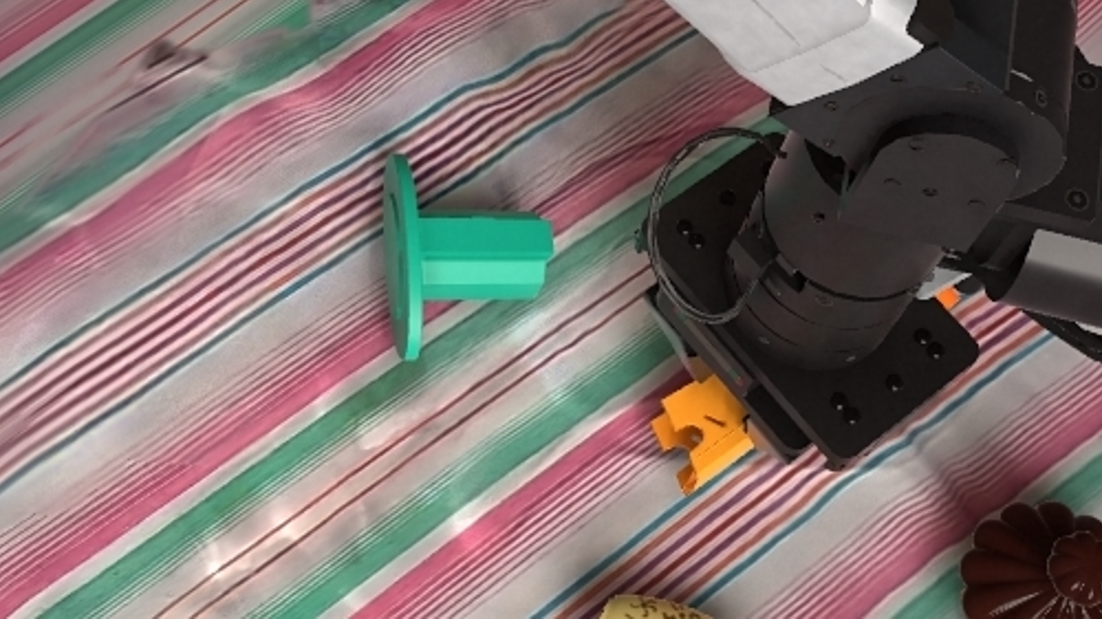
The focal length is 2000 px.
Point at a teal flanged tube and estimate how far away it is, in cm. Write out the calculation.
Position in the image: (439, 241)
Edges: (383, 255), (553, 255)
Size in pixels = 553 - 383 = 170 px
Actual size ≈ 6.4 cm
Distance from the camera = focal length · actual size / size in pixels = 2000 · 6.4 / 170 = 75.3 cm
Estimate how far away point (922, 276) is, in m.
0.587
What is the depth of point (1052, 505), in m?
0.723
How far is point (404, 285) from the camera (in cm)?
73.1
